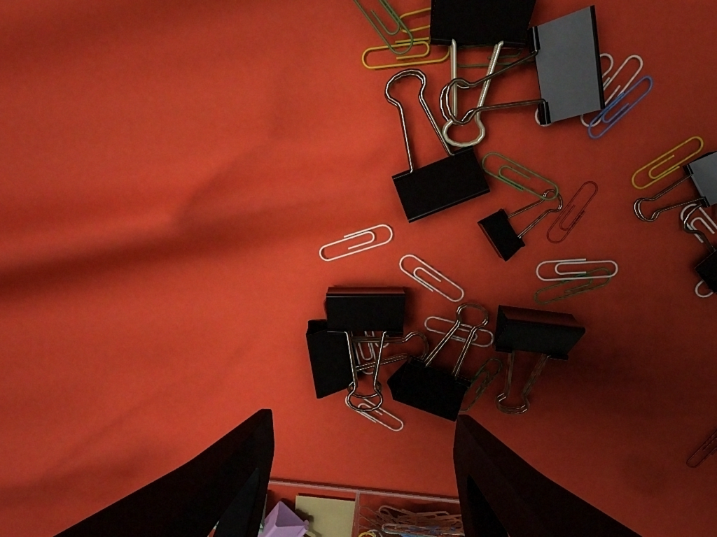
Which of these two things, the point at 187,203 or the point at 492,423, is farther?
the point at 492,423

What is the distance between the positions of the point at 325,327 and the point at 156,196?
3.32 inches

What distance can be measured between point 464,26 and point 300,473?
0.683ft

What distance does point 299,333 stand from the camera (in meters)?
0.183

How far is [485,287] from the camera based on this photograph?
0.173 meters

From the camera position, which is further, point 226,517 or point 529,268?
point 529,268

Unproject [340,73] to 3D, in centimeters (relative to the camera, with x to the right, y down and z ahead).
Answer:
(-0.7, -7.1, 14.9)

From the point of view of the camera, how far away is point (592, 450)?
0.197 m

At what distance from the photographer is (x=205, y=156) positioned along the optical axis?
148mm

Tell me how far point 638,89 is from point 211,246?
0.170 metres

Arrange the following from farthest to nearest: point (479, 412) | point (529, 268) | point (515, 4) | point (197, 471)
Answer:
point (479, 412) → point (529, 268) → point (515, 4) → point (197, 471)

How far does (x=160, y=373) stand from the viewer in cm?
18.5

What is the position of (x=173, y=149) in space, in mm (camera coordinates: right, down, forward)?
(-67, -43, 149)

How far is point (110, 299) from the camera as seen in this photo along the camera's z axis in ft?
0.584

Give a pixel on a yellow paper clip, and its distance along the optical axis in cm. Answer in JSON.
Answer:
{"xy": [634, 184], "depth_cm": 15.5}

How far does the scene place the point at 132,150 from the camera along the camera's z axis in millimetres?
150

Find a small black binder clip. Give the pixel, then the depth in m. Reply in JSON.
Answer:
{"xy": [498, 239], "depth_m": 0.159}

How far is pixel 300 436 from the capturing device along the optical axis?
20.0 cm

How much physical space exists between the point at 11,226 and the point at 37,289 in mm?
31
